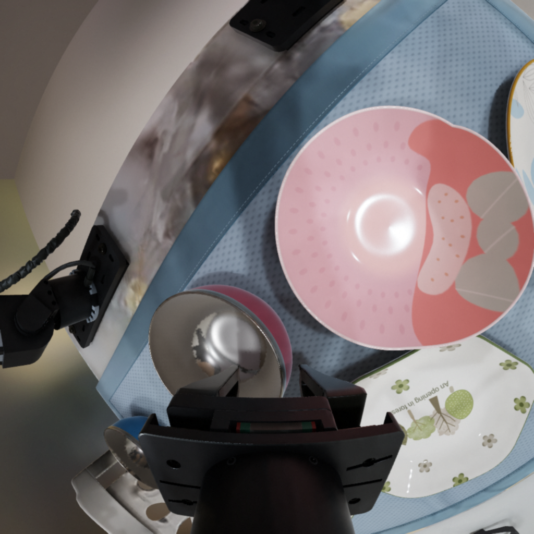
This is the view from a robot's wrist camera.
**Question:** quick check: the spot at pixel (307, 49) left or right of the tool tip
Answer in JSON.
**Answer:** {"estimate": "right"}

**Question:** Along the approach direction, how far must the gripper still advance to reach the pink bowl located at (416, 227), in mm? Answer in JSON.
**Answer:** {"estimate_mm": 8}

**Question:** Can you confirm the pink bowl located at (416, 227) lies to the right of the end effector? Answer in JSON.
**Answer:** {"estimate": true}

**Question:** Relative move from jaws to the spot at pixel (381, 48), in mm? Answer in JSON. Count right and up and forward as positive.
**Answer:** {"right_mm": 92, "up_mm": 253, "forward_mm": 17}

